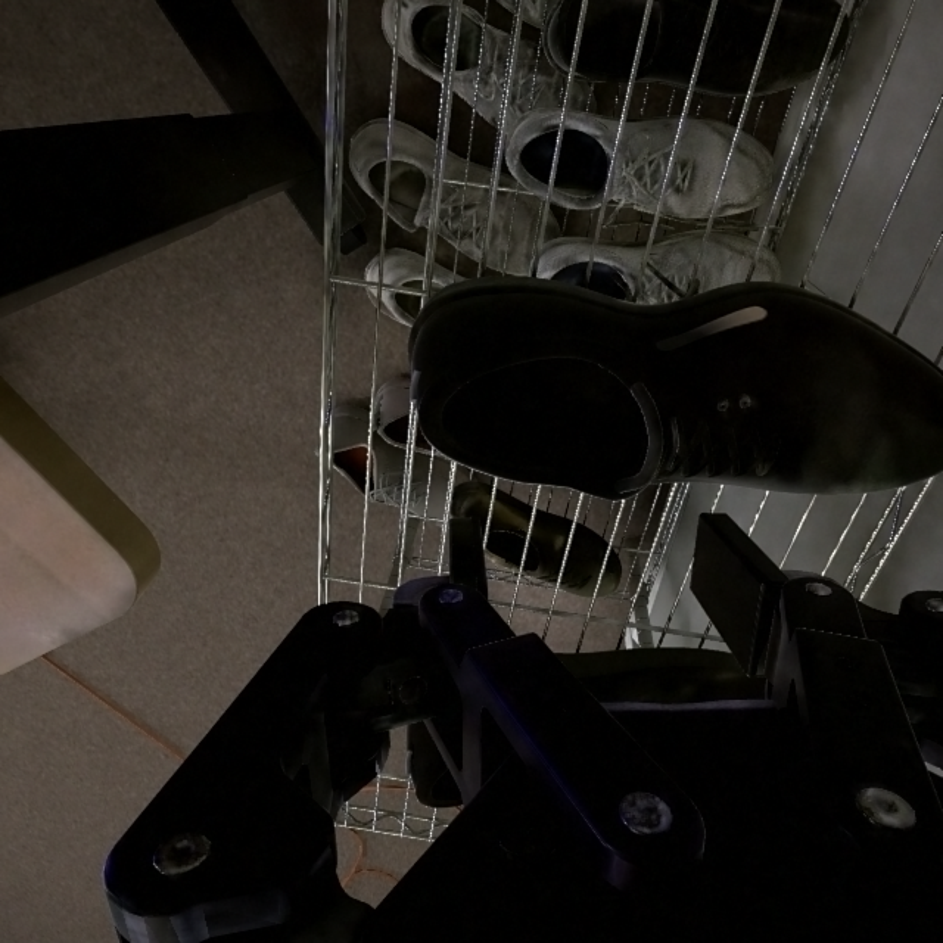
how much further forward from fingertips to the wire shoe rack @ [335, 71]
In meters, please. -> 0.251 meters in the pointing direction.
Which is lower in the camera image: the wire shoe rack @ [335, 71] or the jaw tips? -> The jaw tips are lower in the camera image.
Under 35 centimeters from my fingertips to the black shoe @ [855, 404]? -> yes
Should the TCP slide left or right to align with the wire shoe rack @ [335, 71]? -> Pretty sure it's left.
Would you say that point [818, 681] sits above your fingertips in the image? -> No.
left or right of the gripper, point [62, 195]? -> Looks like left.
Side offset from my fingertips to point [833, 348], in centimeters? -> 16.2 centimeters right.
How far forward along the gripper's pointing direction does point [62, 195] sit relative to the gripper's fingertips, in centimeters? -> 30.7 centimeters or so.
